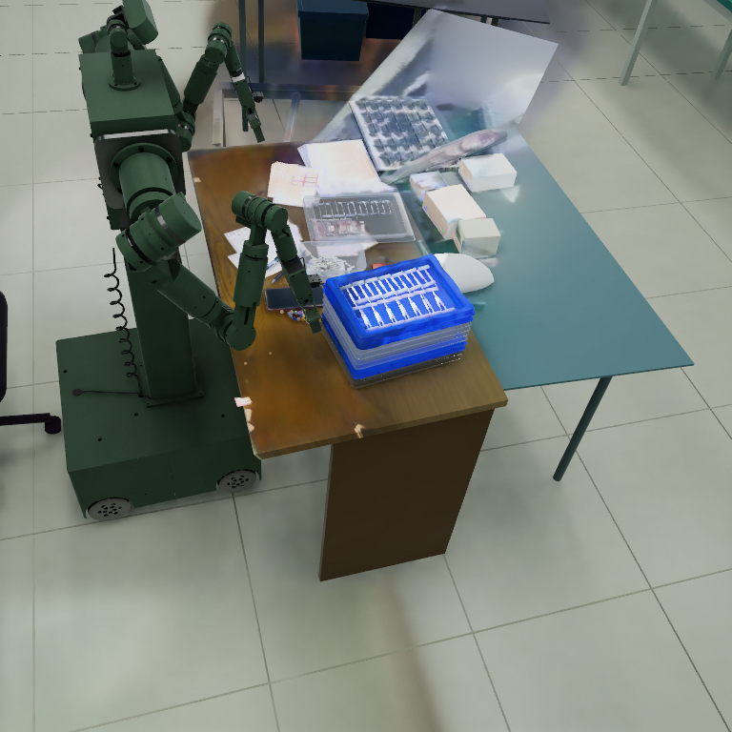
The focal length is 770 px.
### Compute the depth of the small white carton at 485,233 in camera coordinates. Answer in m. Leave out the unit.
2.27

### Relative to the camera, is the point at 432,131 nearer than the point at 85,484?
no

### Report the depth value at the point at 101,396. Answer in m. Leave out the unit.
2.42

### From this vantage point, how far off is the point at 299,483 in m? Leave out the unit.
2.65

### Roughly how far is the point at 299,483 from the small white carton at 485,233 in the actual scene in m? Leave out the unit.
1.05

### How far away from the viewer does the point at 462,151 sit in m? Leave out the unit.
2.63

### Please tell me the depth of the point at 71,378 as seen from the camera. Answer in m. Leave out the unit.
2.46

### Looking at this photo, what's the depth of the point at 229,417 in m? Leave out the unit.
2.41

